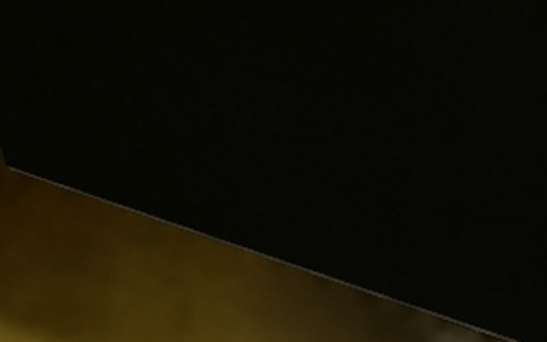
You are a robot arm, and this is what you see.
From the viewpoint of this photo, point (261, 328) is 0.258 m away.
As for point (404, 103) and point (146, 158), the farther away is point (146, 158).
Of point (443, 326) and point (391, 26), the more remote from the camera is point (443, 326).
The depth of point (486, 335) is 0.251 m.
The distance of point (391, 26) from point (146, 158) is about 0.087 m.
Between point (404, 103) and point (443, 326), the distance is 0.058 m.
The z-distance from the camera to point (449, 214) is 0.238 m.
